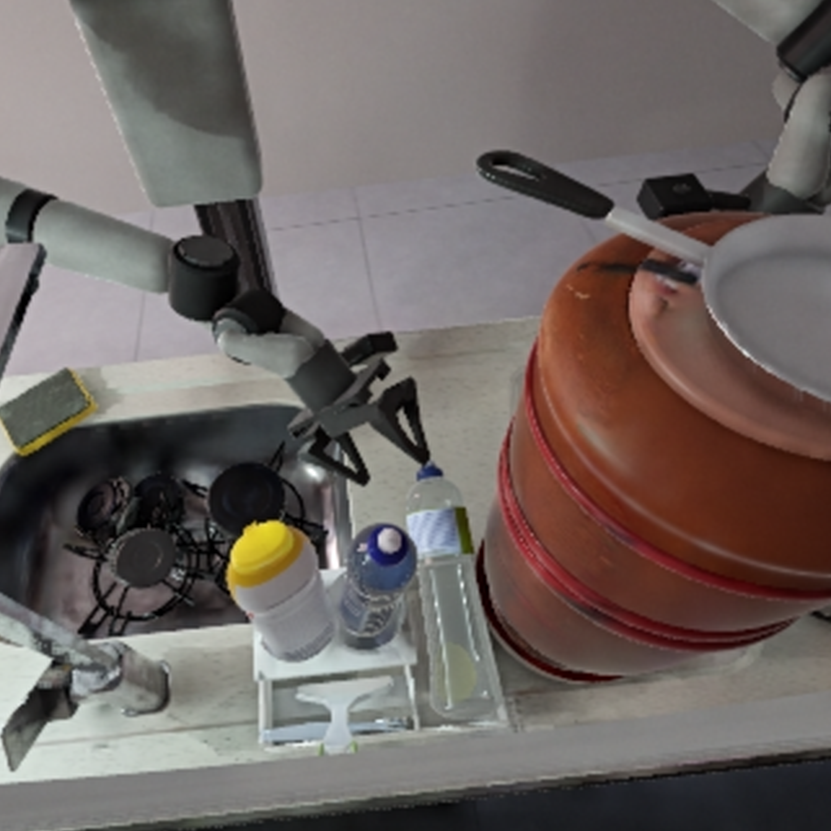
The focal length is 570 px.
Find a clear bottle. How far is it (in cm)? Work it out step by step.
Pixel: (443, 531)
Opposite edges: (424, 479), (470, 716)
Size in the image = √((470 - 424)² + (716 - 479)²) = 241 px
Real size ≈ 21.2 cm
Distance from the camera = focal length × real size / size in the image = 570 × 21.2 / 241 = 50.1 cm
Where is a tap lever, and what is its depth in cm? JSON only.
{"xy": [24, 731], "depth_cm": 48.6}
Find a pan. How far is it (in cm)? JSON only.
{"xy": [777, 283], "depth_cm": 26.8}
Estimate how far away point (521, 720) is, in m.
0.542
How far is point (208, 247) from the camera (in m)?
0.515
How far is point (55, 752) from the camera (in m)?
0.555
